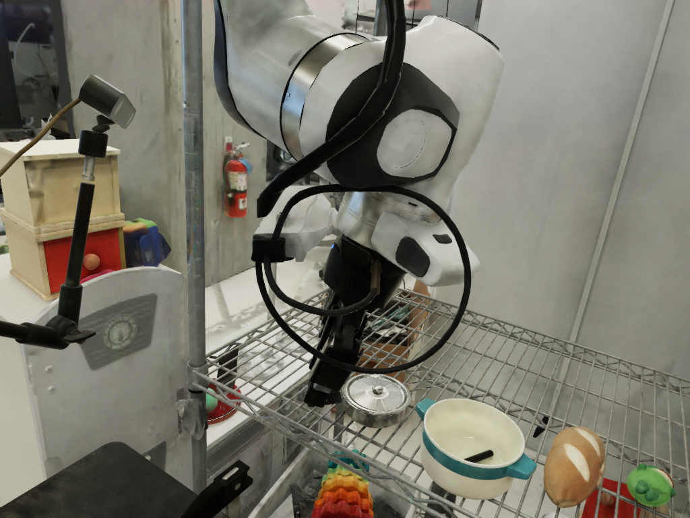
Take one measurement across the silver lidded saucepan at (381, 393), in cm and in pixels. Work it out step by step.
True size ≈ 9.8 cm
Opposite edges: (343, 392), (410, 395)
Size in the image = √((410 - 343)² + (395 - 392)²) = 67 px
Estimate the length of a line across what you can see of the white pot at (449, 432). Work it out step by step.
True size ≈ 12.6 cm
Opposite edges: (419, 449), (524, 449)
Size in the image = 524 - 419 = 105 px
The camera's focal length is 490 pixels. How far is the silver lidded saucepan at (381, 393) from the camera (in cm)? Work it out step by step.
Distance from the camera = focal length · true size / size in the image = 490 · 9.8 / 67 = 71.7 cm
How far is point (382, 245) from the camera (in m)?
0.393
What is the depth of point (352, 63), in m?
0.291
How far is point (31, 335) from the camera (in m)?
0.512
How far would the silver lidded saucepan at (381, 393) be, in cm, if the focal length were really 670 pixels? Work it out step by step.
Distance from the camera = focal length · true size / size in the image = 670 · 9.8 / 67 = 98.0 cm
